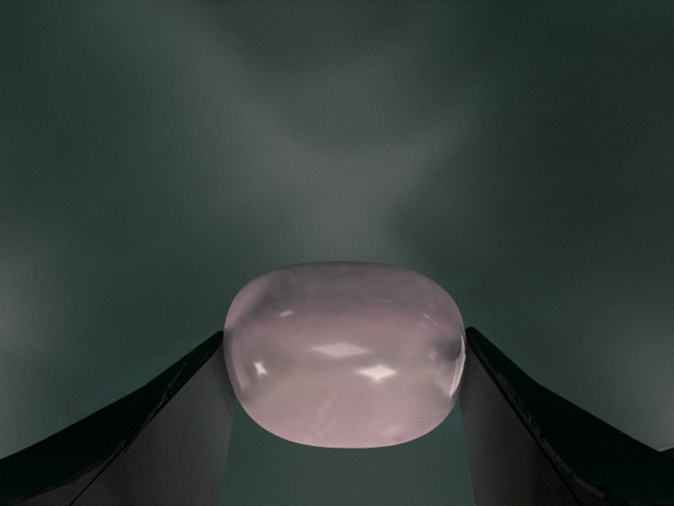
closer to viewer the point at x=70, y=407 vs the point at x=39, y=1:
point at x=39, y=1
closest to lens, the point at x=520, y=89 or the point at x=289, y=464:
point at x=520, y=89
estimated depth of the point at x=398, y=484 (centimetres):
37.0
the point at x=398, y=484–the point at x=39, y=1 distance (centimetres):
29.6
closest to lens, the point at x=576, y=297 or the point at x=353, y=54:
point at x=353, y=54
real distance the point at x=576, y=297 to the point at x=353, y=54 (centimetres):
13.0
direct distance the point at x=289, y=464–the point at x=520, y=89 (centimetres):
23.0
